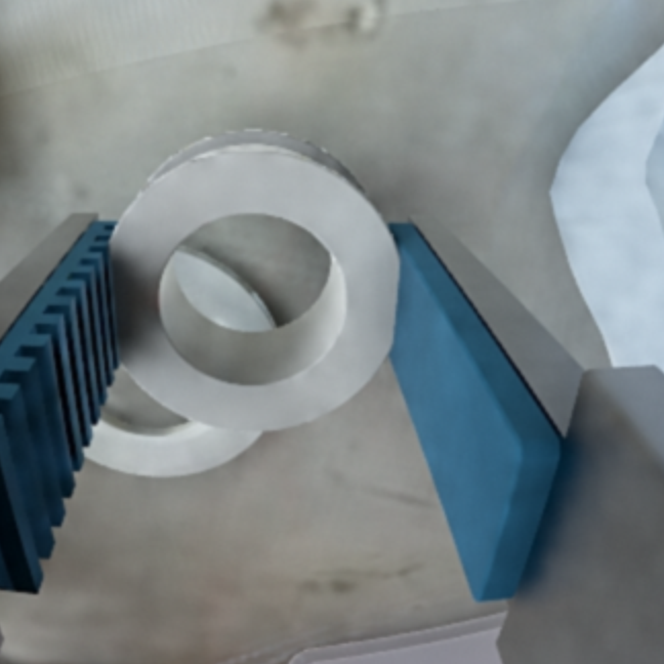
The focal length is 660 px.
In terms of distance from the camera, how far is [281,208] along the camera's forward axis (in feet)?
0.23

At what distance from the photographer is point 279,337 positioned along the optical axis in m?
0.09

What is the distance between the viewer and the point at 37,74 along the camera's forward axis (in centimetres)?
9.6

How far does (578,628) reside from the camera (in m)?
0.04

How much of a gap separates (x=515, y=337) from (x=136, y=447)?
93 millimetres

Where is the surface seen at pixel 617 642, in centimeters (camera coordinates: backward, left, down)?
(-3.2, -1.6, 1.8)

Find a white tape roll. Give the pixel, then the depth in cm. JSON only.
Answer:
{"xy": [316, 355], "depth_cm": 8.2}

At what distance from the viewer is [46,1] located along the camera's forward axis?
0.09 m

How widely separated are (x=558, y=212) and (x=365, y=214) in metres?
0.05

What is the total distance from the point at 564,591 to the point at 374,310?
0.04m

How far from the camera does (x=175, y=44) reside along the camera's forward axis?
97 mm

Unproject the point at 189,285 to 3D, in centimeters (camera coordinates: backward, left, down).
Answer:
(-11.2, 2.5, -0.8)

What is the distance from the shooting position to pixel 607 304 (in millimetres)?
98

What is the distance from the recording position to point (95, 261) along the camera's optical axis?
0.217ft
